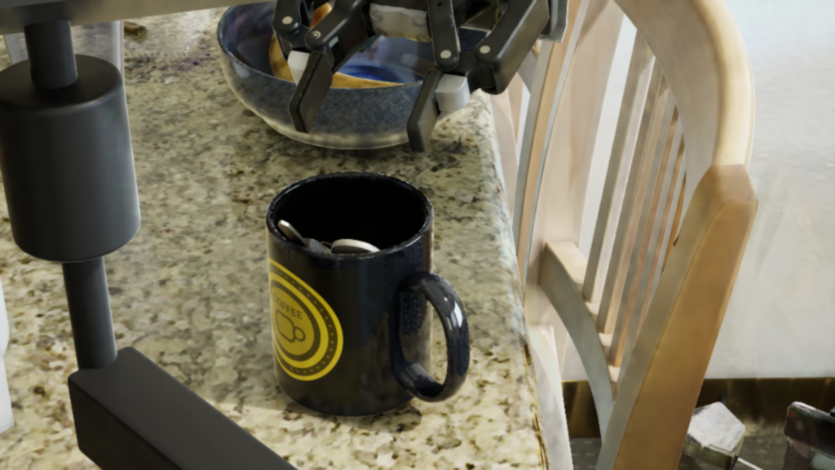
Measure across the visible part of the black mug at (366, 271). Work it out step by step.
Actual size ≈ 12.5 cm
Edges: (360, 171), (375, 414)
Size in the image = √((375 - 360)² + (414 - 171)²) = 243 px
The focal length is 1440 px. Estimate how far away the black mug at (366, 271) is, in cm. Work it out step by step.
Distance from the camera = focal length · actual size / size in the image = 1440 · 12.5 / 243 = 74.1 cm
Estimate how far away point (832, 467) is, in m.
1.028
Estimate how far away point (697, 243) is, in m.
0.803
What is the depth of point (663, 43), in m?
1.052
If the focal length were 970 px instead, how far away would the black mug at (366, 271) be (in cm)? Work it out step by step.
Distance from the camera = focal length · actual size / size in the image = 970 · 12.5 / 243 = 49.9 cm
